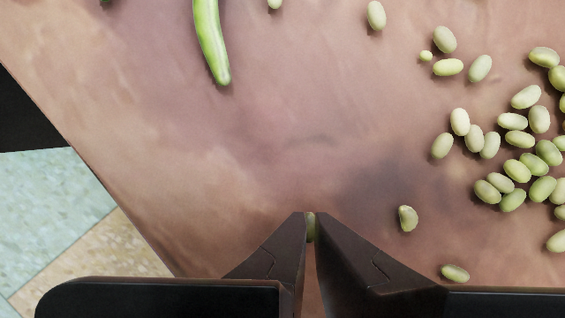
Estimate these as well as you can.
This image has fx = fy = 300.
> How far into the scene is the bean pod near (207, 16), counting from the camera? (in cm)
11.4
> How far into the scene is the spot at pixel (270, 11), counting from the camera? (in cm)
12.3
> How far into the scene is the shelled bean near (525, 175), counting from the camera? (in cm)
12.2
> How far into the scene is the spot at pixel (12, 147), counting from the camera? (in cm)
37.5
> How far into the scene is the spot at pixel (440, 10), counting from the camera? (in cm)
12.2
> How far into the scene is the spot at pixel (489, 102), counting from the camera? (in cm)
12.5
